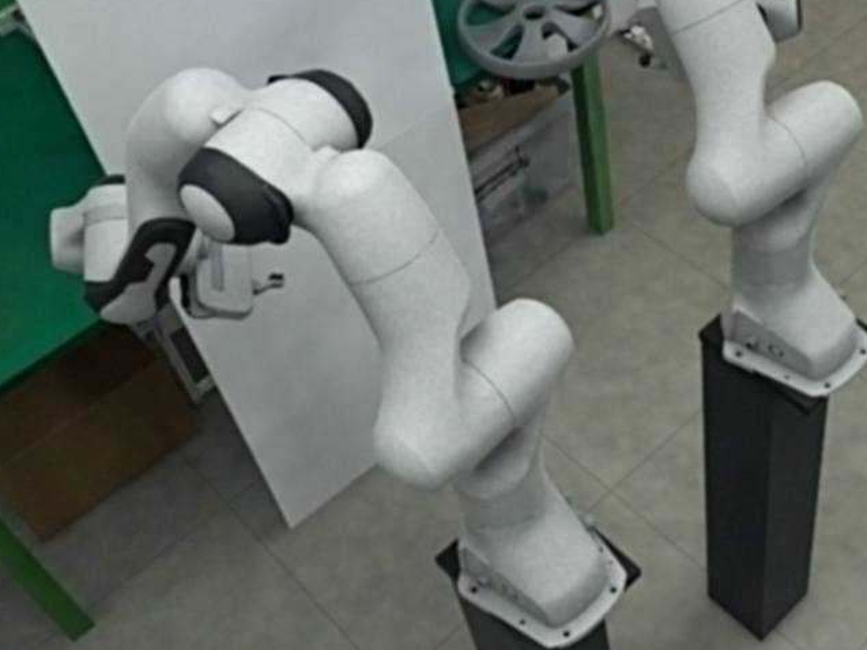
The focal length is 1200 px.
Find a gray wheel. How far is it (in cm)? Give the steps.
Position in the image: (512, 0)
Endpoints: (455, 21), (610, 21)
Size in pixels = 610 - 455 = 155 px
Real size ≈ 29.3 cm
Depth = focal length · real size / size in pixels = 1200 · 29.3 / 155 = 226.8 cm
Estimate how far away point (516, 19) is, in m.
2.254
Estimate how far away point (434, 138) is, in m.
2.238
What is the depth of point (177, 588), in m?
2.513
